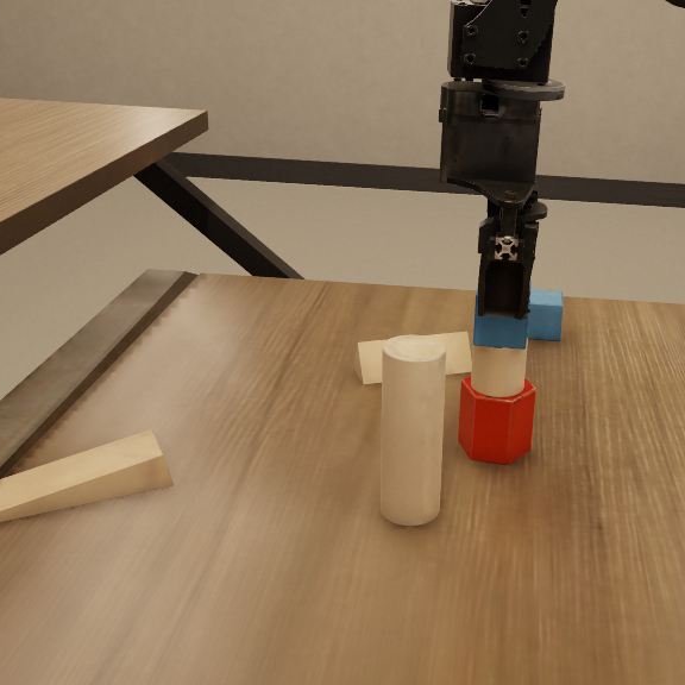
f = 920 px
### Jaw opening for the tall wooden cylinder seen at column 413, row 372, in centimeters? Leave out the unit.
2.9

### Which one is closer up, the short wooden cylinder seen at column 486, row 360 or the tall wooden cylinder seen at column 413, row 372?
tall wooden cylinder

### Estimate how far from the lens the wooden block seen at column 26, row 496 is. (Unit: centimeters) Leave out the unit.
44.0

### distance from camera to the red hexagonal block seen at column 504, row 419, in centimeters? Leave out the unit.
49.3

### how long the tall wooden cylinder seen at column 413, row 372 in real life
(Unit: centimeters) Leave out the unit.
9.4

